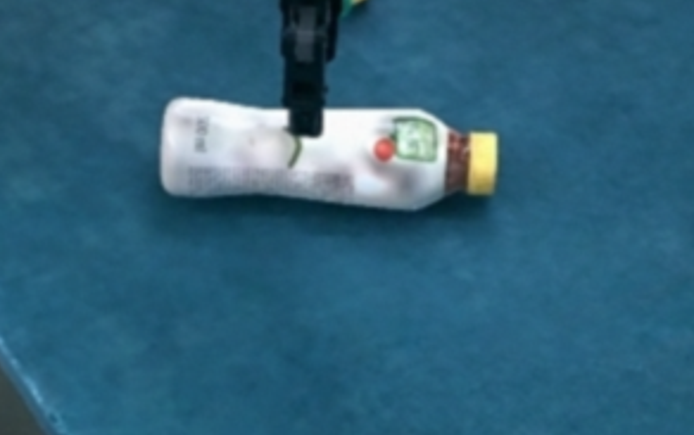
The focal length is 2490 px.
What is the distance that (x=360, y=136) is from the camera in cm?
163.4

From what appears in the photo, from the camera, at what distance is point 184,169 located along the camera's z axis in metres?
1.639

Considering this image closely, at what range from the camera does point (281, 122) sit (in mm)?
1644

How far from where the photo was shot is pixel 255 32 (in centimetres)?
178.9

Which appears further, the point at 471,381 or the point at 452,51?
the point at 452,51

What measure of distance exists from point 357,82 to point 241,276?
197 mm

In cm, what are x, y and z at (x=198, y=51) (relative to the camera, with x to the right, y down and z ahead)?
(-10.6, -11.9, 177.5)

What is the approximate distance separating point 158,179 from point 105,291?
104 mm

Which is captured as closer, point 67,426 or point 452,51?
point 67,426

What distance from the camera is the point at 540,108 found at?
174.4 cm

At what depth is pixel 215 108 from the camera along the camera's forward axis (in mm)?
1649

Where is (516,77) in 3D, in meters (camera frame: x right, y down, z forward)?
(0.120, -0.099, 1.764)

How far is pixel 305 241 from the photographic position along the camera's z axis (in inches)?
65.25

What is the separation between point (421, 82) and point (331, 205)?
13.4 centimetres

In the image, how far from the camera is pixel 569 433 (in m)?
1.555

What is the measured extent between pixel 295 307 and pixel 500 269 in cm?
13.9
